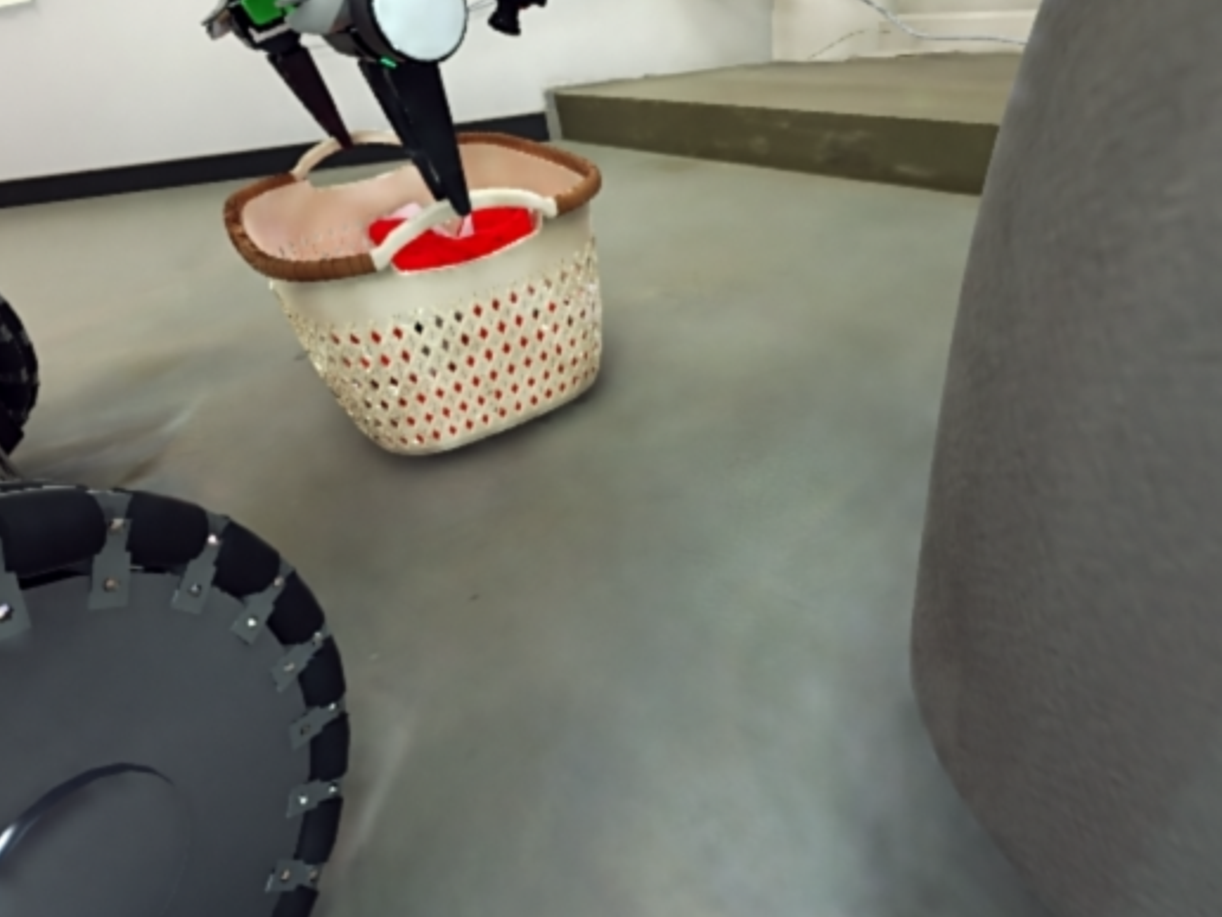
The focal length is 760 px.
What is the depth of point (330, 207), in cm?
65.1
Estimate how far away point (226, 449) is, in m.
0.587
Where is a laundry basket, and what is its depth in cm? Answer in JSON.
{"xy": [266, 221], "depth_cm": 61.1}
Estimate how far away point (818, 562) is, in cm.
40.5
